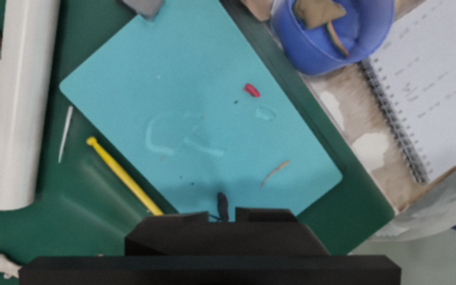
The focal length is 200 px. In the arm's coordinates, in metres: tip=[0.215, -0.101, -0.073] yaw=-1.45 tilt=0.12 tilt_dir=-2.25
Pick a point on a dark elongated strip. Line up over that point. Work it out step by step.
Dark elongated strip: pixel (221, 209)
Spot straight below the gripper: (220, 207)
Offset right in the picture ≈ 0.001 m
Offset up in the picture ≈ -0.002 m
Picture right, in the arm's axes = (cos(yaw), sin(yaw)) = (cos(-1.45), sin(-1.45)) = (0.121, -0.993)
Picture up, in the arm's axes = (-sin(yaw), cos(yaw)) = (0.993, 0.121)
Move = offset right × picture right + offset up × picture up = 0.001 × (0.121, -0.993) + (-0.002) × (0.993, 0.121) = (-0.002, -0.001) m
Target = tip + move = (0.215, -0.101) + (-0.002, -0.001) = (0.213, -0.102) m
Distance to move = √((-0.002)² + (-0.001)²) = 0.002 m
Already lined up (within 0.02 m)? 0.002 < 0.02, so yes
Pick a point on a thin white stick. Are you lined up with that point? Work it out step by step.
Thin white stick: pixel (64, 136)
Spot straight below the gripper: (220, 207)
Offset right in the picture ≈ -0.124 m
Offset up in the picture ≈ 0.060 m
Picture right, in the arm's axes = (cos(yaw), sin(yaw)) = (cos(-1.45), sin(-1.45)) = (0.121, -0.993)
Picture up, in the arm's axes = (-sin(yaw), cos(yaw)) = (0.993, 0.121)
Move = offset right × picture right + offset up × picture up = -0.124 × (0.121, -0.993) + 0.060 × (0.993, 0.121) = (0.045, 0.130) m
Target = tip + move = (0.215, -0.101) + (0.045, 0.130) = (0.260, 0.029) m
Distance to move = √(0.045² + 0.130²) = 0.138 m
Lined up (within 0.02 m)? 0.138 ≥ 0.02, so no
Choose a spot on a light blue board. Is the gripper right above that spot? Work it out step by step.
Light blue board: pixel (178, 98)
Spot straight below the gripper: (220, 207)
Offset right in the picture ≈ -0.032 m
Offset up in the picture ≈ 0.091 m
Picture right, in the arm's axes = (cos(yaw), sin(yaw)) = (cos(-1.45), sin(-1.45)) = (0.121, -0.993)
Picture up, in the arm's axes = (-sin(yaw), cos(yaw)) = (0.993, 0.121)
Move = offset right × picture right + offset up × picture up = -0.032 × (0.121, -0.993) + 0.091 × (0.993, 0.121) = (0.086, 0.043) m
Target = tip + move = (0.215, -0.101) + (0.086, 0.043) = (0.301, -0.058) m
Distance to move = √(0.086² + 0.043²) = 0.096 m
Lined up (within 0.02 m)? 0.096 ≥ 0.02, so no
